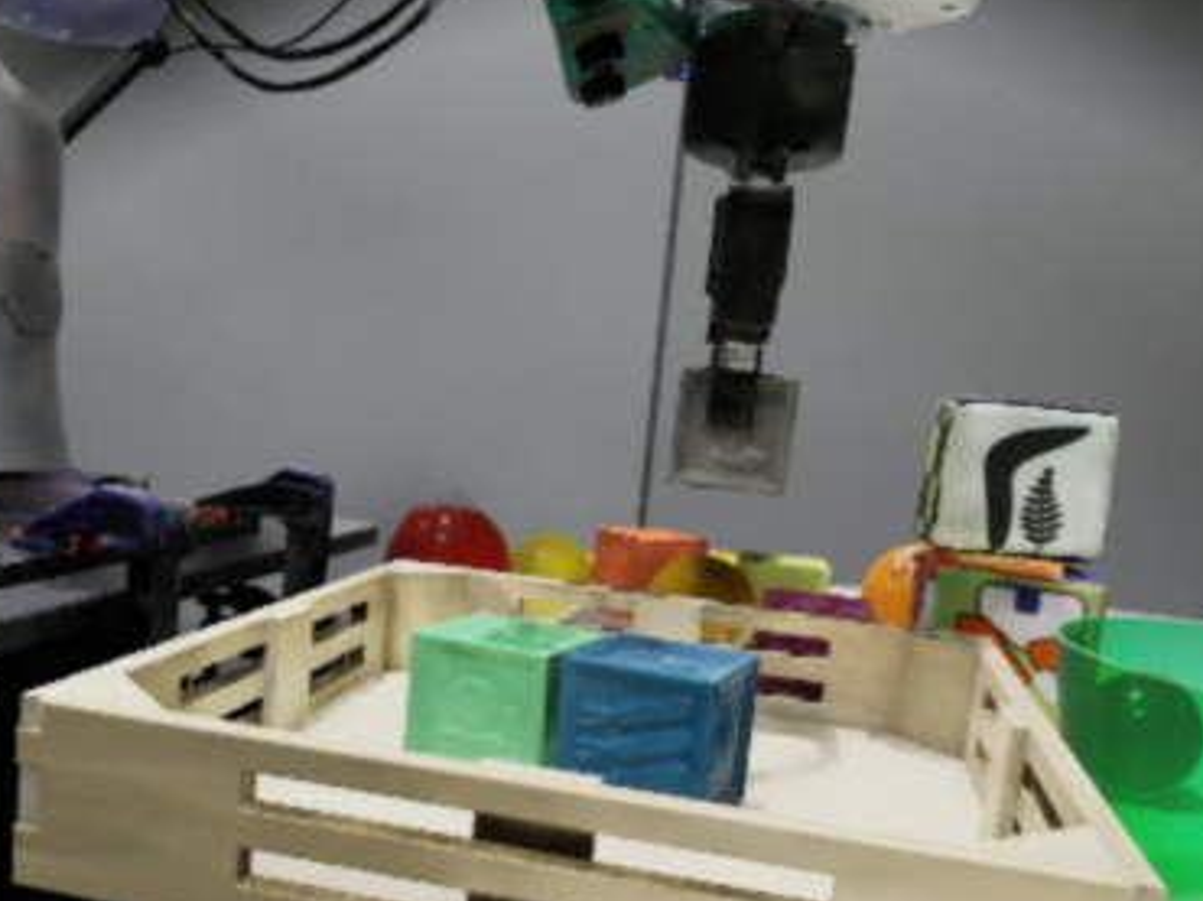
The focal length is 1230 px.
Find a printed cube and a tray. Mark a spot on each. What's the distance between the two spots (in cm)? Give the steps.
Printed cube: at (1051, 463), depth ≈ 58.2 cm
Tray: at (931, 785), depth ≈ 48.8 cm
Difference across the image ≈ 16.2 cm
Depth difference = 58.2 - 48.8 = 9.4 cm
Total distance = √(difference across the image² + depth difference²) = √(16.2² + 9.4²) = 18.7 cm
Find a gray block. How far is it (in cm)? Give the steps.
Position in the image: (762, 447)
Edges: (676, 423), (792, 438)
Apparent size = √((792 - 676)² + (438 - 423)²) = 117 px
Physical size ≈ 5.3 cm
Depth = focal length × physical size / apparent size = 1230 × 5.3 / 117 = 55.7 cm
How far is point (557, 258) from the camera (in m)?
1.649
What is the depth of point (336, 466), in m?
1.757
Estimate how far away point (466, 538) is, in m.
0.680
